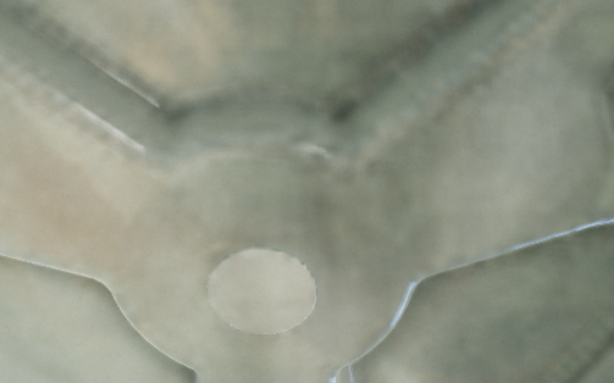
**Question:** Kindly provide the distance between pixel x=446, y=178 and pixel x=597, y=292. Use centimetres. Round it. Leave out the unit.
**Answer:** 7

**Question:** Roughly how far is pixel x=466, y=228 from pixel x=210, y=99 in the actual scene? Use centimetres. Round it. Leave out the unit.
**Answer:** 6

**Question:** Measure how far pixel x=501, y=14 and pixel x=34, y=287 are from each other. Use centimetres. Round it. Leave out the unit.
**Answer:** 13

**Question:** Give me the range from the camera to pixel x=501, y=14. Use centimetres. Round it. Leave out the unit.
**Answer:** 9

